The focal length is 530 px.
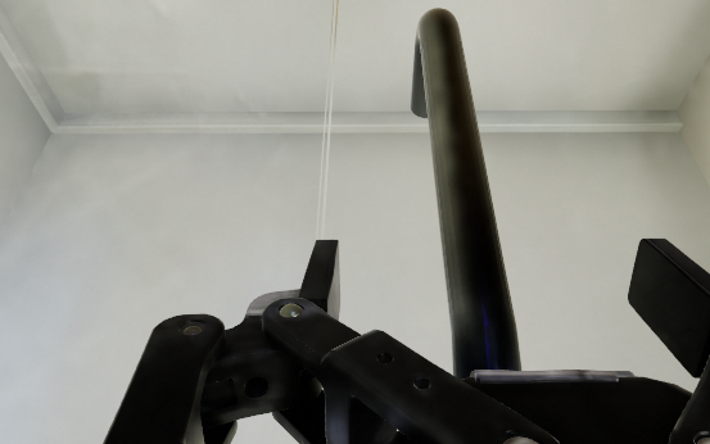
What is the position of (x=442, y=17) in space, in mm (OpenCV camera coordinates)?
(39, -92, 241)

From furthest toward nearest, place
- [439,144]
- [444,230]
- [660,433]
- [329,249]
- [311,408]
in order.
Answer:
[439,144] → [444,230] → [329,249] → [311,408] → [660,433]

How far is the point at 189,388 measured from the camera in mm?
90

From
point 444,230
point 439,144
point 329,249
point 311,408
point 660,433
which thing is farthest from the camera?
point 439,144

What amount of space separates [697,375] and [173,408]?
0.117 m

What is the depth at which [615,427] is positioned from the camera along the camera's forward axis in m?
0.081

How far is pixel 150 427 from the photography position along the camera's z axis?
0.081 m

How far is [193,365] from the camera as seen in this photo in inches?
3.75

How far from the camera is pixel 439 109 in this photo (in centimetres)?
20.5

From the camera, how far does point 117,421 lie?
0.271 feet

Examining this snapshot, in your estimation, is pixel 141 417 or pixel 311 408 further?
pixel 311 408

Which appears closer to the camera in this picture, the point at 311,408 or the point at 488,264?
the point at 311,408

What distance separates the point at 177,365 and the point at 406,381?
0.136ft

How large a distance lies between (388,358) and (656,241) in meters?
0.098

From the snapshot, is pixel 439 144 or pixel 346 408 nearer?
pixel 346 408

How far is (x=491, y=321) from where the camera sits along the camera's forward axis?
146 millimetres

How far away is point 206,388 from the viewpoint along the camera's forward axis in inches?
4.27

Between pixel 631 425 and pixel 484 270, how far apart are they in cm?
7.7

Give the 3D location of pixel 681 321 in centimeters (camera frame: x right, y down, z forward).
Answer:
(8.1, 2.5, 13.0)

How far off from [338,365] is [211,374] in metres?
0.031

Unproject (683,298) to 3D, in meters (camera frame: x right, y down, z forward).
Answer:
(0.081, 0.019, 0.128)

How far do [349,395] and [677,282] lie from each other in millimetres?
93

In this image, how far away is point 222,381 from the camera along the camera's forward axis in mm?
110
